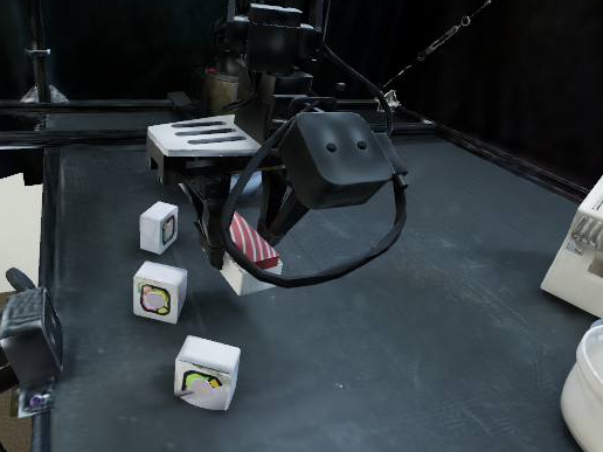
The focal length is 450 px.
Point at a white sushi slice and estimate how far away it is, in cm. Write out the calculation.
Pixel: (200, 379)
Endpoints: (197, 406), (214, 341)
Size in the image = √((214 − 197)² + (406 − 341)²) = 67 px
Actual size ≈ 4.5 cm
Distance = focal length × actual size / size in the image = 450 × 4.5 / 67 = 30.2 cm
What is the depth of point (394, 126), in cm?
87.5
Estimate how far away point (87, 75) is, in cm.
81.2
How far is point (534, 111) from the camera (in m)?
0.74
